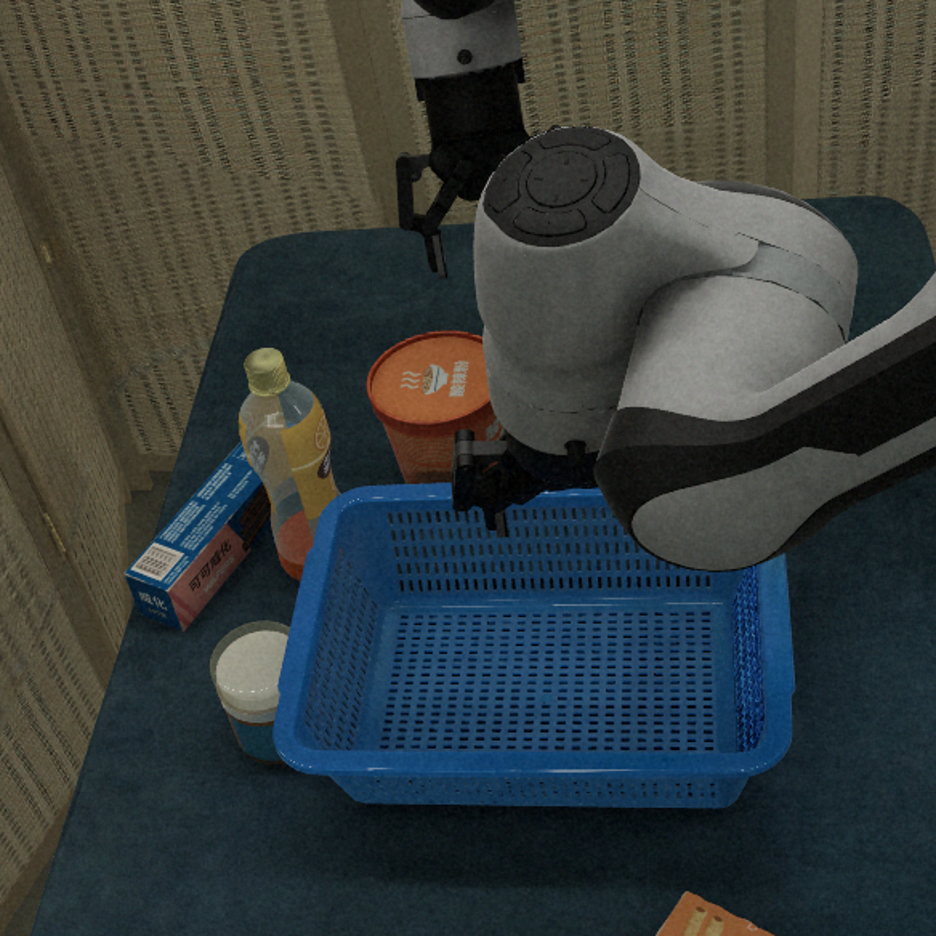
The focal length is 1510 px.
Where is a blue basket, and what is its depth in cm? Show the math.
Pixel: (752, 589)
Edges: (287, 641), (793, 649)
Span in the image = √((793 - 287)² + (649 - 641)²) = 506 px
Real span ≈ 35.8 cm
Depth = focal length × real span / span in the image = 1510 × 35.8 / 506 = 106.8 cm
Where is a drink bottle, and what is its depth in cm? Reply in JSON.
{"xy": [295, 483], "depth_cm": 120.8}
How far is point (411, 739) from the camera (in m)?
1.150
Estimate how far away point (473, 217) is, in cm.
203.4
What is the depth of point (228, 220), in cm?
209.6
